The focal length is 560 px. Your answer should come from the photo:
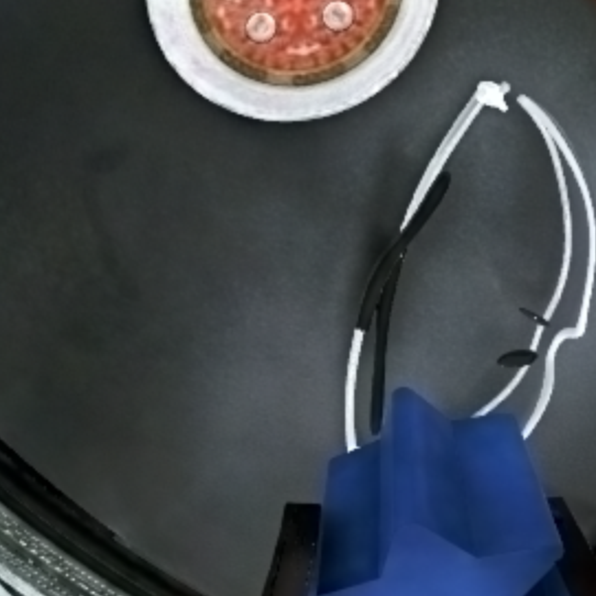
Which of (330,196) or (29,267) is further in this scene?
(29,267)

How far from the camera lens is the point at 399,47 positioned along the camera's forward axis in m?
0.143

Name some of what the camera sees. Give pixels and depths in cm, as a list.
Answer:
- clear safety glasses (581,203): 15.5 cm
- blue block (445,522): 8.2 cm
- plate (300,34): 15.2 cm

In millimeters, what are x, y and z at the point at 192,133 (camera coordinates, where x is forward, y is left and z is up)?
(171, 35, 52)

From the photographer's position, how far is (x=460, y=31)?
150 millimetres

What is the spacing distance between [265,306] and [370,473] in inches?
3.57

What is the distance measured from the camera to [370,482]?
10.7 centimetres

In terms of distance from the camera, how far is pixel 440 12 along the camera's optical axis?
0.486 ft

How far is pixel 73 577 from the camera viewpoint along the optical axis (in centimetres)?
29.5

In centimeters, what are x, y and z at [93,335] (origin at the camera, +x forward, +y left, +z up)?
(20.4, 7.8, -1.6)

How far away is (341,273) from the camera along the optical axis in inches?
7.20

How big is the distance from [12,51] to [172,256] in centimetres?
9.5

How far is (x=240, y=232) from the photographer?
0.182 meters

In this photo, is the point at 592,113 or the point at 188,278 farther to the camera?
the point at 188,278

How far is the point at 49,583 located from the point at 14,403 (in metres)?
0.136

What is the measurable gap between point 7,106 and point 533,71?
0.182m

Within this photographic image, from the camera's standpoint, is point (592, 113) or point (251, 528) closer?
point (592, 113)

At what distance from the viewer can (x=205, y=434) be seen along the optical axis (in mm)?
214
